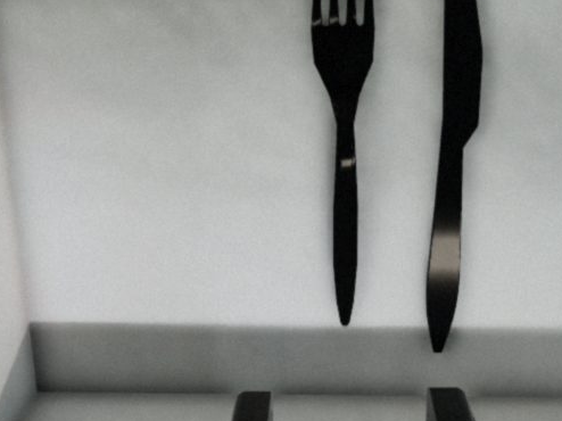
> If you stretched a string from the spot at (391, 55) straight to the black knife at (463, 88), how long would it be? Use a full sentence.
The direct distance between the spot at (391, 55) and the black knife at (463, 88) works out to 3.0 cm.
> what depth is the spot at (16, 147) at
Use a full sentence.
Seen from the camera, the spot at (16, 147) lies at a depth of 33.5 cm.
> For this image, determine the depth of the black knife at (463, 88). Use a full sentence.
The camera is separated from the black knife at (463, 88) by 31.0 cm.
